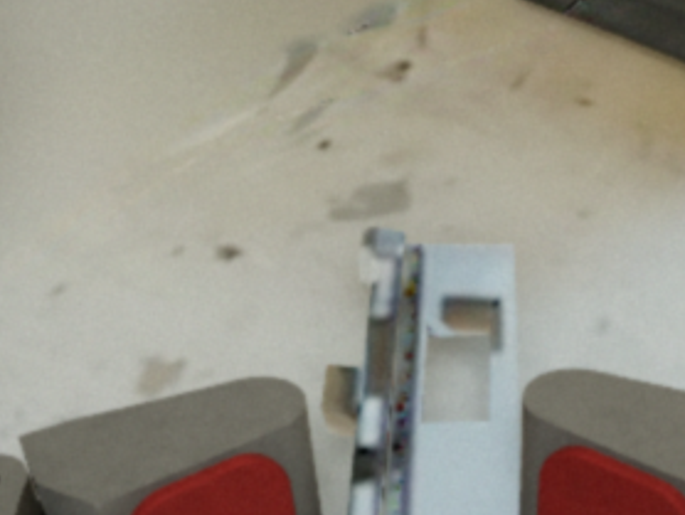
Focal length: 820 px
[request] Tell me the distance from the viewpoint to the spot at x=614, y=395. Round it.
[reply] 13 cm
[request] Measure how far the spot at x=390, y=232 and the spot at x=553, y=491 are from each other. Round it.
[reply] 8 cm
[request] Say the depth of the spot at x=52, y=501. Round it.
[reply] 12 cm
